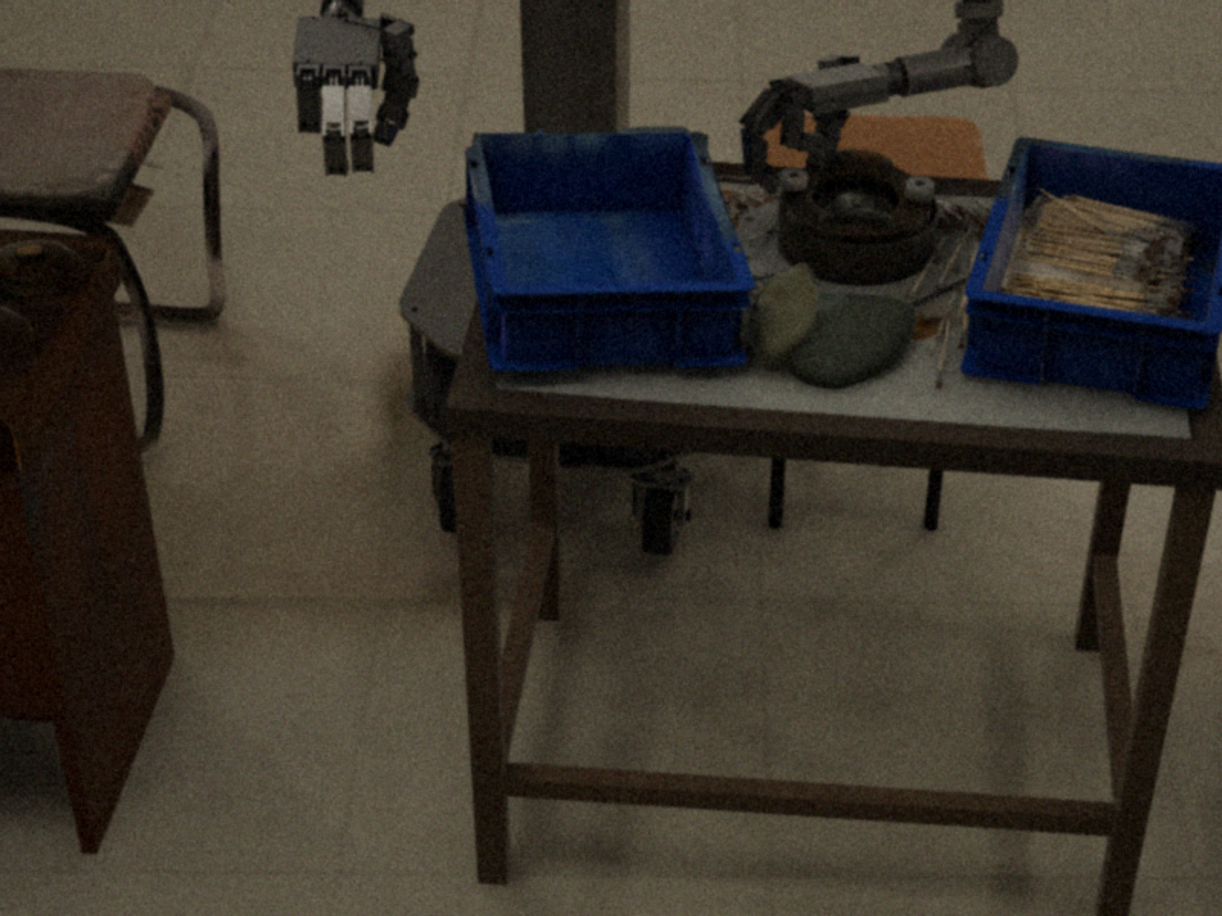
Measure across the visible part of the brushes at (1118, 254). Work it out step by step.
Real span ~ 22.4 cm
Endpoints: (1015, 240), (1189, 265)
Span in pixels = sqrt((1189 - 1015)**2 + (265 - 240)**2) = 176 px
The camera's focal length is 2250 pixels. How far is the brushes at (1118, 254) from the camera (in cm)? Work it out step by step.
Distance = focal length * real span / span in pixels = 2250 * 22.4 / 176 = 286.4 cm
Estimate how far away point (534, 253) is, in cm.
283.8
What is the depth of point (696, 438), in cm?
260.9
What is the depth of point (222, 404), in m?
3.962
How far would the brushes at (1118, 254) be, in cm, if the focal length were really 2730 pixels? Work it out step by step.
Distance = focal length * real span / span in pixels = 2730 * 22.4 / 176 = 347.5 cm
